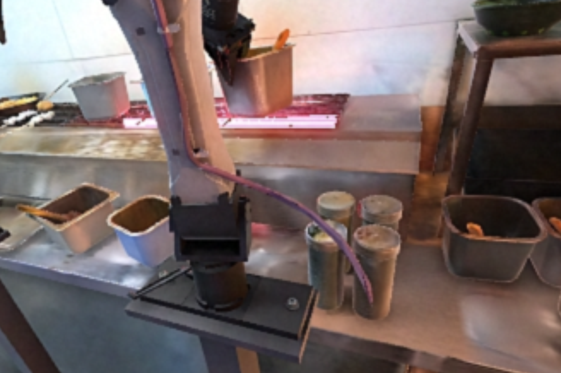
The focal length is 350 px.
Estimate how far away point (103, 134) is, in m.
0.932
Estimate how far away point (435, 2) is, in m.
0.764
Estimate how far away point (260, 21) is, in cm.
91.8
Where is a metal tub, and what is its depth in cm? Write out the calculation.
Pixel: (265, 71)
Edges: (222, 93), (292, 71)
Size in the image = sqrt((292 - 222)**2 + (93 - 71)**2) = 73 px
Actual size ~ 13.1 cm
Depth = focal length * actual size / size in the image = 350 * 13.1 / 73 = 62.8 cm
